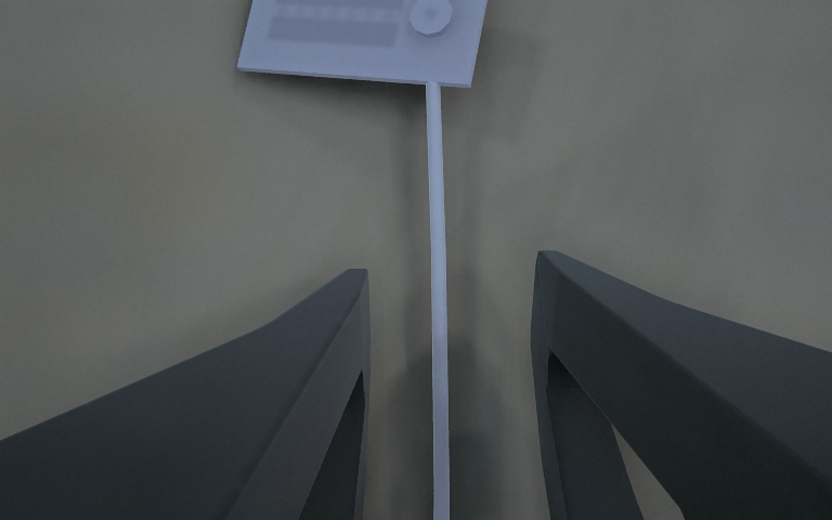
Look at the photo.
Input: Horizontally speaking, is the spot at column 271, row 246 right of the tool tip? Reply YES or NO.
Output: NO
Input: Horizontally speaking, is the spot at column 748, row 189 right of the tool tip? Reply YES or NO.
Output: YES
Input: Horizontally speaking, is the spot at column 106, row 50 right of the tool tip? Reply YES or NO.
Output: NO
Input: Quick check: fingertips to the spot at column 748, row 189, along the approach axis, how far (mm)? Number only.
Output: 26
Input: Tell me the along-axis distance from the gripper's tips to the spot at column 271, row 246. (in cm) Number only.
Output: 1.9
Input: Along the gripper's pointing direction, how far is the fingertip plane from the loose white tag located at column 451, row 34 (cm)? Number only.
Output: 3.3
